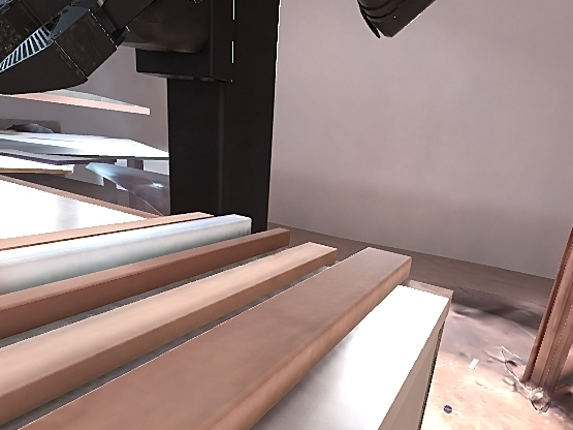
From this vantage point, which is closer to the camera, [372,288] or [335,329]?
[335,329]

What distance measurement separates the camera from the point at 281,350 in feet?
0.44

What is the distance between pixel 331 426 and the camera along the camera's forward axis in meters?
0.12

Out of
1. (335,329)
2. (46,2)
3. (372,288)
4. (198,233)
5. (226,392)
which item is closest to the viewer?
(226,392)

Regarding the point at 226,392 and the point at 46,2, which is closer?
the point at 226,392

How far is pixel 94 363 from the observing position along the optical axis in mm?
138

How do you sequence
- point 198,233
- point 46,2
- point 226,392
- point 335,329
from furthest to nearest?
point 46,2, point 198,233, point 335,329, point 226,392

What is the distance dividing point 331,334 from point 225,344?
0.158 ft

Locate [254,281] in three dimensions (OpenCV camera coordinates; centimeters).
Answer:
(-1.5, 4.1, 21.6)

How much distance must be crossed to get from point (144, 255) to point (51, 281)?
0.06 m

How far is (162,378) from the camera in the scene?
116 mm

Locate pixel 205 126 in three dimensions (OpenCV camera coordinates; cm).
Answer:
(-14.3, -15.8, 80.8)

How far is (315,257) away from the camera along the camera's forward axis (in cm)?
27.1

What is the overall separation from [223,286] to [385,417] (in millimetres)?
111

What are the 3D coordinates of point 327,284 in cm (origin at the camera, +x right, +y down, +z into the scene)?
(2.5, 4.1, 20.3)

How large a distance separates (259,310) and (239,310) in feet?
0.13

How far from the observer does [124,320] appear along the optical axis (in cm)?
16.3

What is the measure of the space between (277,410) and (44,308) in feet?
0.37

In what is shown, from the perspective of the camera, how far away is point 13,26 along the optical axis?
1.103ft

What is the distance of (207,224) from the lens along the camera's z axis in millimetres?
308

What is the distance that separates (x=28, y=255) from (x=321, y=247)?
18.0 cm

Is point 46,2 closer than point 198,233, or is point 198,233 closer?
point 198,233

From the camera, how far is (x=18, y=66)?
280 millimetres
